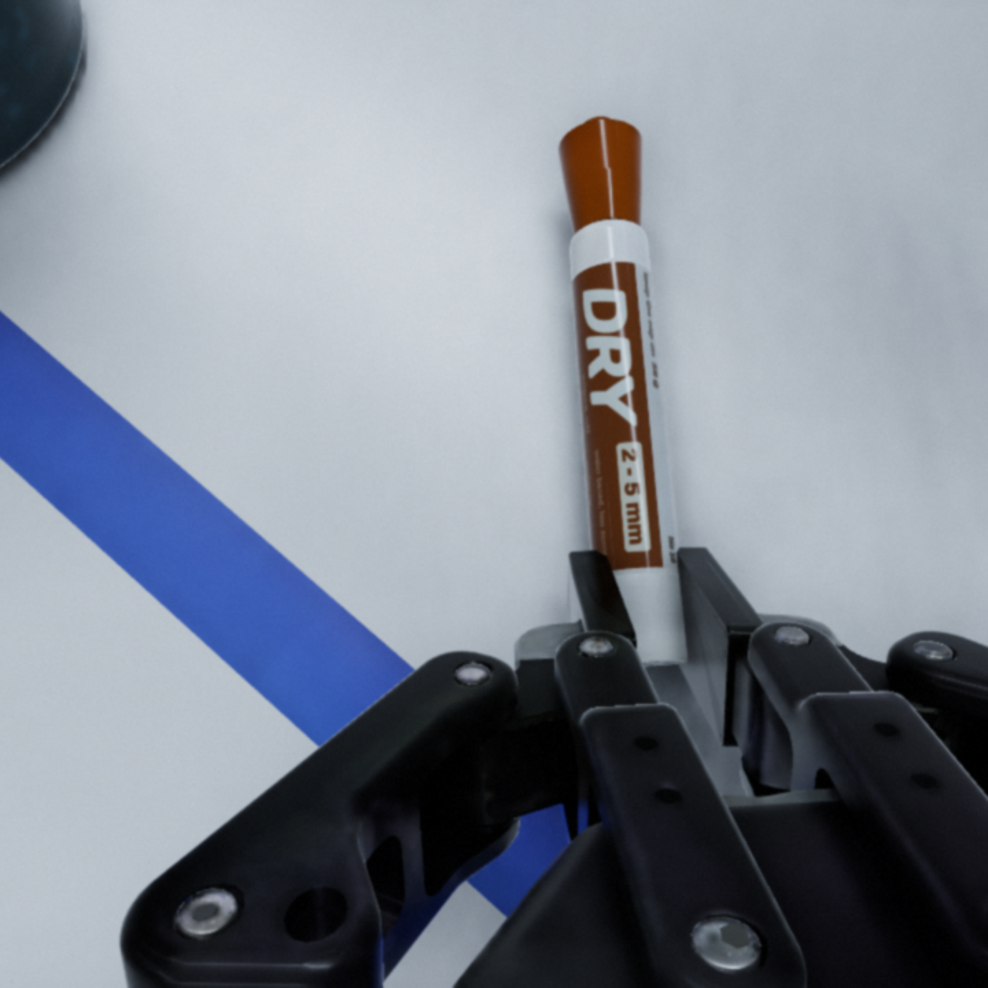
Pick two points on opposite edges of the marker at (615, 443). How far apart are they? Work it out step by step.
Physical size ≈ 1.7 cm
Edge pixels: (583, 447), (668, 439)
Apparent size = √((668 − 583)² + (447 − 439)²) = 85 px
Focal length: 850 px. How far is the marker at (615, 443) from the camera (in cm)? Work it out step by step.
Distance from the camera = focal length × physical size ÷ apparent size = 850 × 1.7 ÷ 85 = 17.0 cm
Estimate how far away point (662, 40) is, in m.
0.221
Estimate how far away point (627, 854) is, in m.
0.079
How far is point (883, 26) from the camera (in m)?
0.224
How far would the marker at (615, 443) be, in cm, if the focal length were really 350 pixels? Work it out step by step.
Distance from the camera = focal length × physical size ÷ apparent size = 350 × 1.7 ÷ 85 = 7.0 cm
